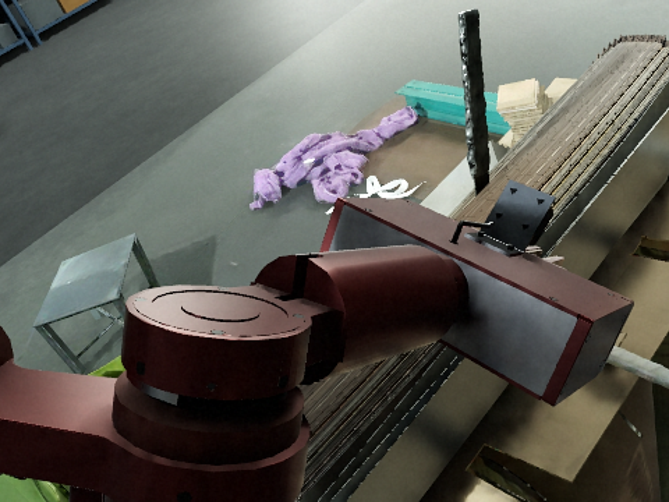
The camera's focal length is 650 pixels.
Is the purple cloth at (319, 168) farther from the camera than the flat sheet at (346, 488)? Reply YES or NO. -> YES
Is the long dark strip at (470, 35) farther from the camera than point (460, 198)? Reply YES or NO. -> NO
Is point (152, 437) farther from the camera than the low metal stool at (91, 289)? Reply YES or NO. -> NO
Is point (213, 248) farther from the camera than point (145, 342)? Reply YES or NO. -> YES
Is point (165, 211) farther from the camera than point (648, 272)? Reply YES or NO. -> YES
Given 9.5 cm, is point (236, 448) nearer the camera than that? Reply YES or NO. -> NO
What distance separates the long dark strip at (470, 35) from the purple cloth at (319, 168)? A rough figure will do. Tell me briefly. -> Best guess: 154 cm.
